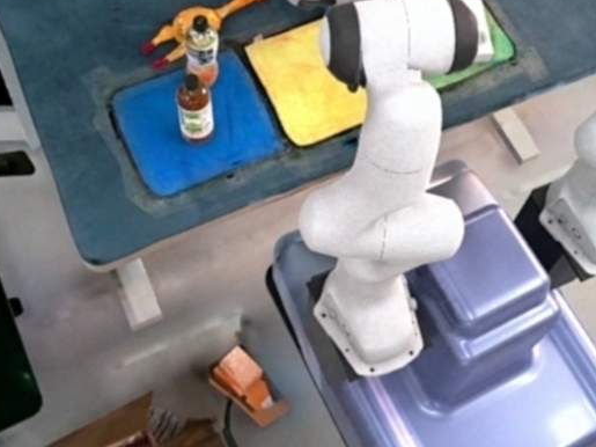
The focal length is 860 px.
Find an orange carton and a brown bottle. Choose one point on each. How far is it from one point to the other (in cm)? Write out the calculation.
Orange carton: at (255, 398), depth ≈ 221.6 cm
Brown bottle: at (191, 108), depth ≈ 165.4 cm
Gap in the image plane ≈ 73.2 cm
Depth gap = 221.6 − 165.4 = 56.2 cm
Straight-line distance = √(gap in the image plane² + depth gap²) = √(73.2² + 56.2²) = 92.3 cm
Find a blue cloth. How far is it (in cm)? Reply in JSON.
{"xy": [163, 174], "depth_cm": 173.6}
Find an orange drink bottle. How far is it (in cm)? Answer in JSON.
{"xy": [207, 72], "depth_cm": 178.8}
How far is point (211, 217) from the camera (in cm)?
170.2
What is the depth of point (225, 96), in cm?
183.8
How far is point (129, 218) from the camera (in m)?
1.687
